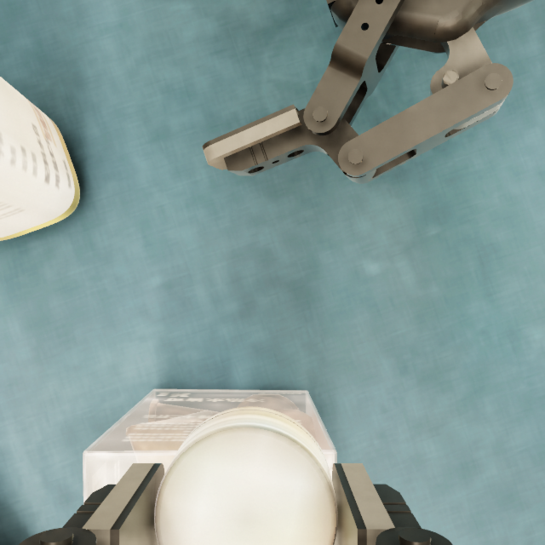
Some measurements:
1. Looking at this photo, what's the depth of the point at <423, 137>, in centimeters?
17.6 cm
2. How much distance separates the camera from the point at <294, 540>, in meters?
0.117 m
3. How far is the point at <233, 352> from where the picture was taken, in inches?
11.3 in
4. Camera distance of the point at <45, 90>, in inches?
11.5 in
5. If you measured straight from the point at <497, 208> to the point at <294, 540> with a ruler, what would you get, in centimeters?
23.1 cm
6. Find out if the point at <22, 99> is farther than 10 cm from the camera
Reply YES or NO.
YES
